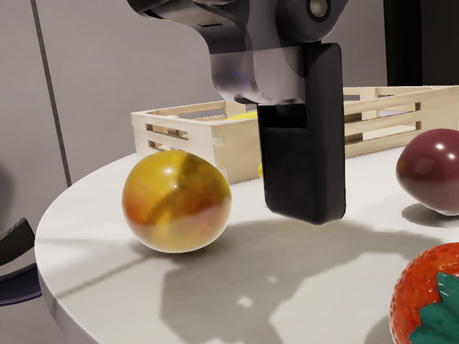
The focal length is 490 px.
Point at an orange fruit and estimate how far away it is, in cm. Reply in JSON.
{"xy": [195, 215], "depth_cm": 25.4}
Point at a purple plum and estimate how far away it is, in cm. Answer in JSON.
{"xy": [458, 170], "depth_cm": 26.4}
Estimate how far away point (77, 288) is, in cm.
24.3
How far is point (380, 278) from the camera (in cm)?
22.0
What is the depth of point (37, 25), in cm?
115.2
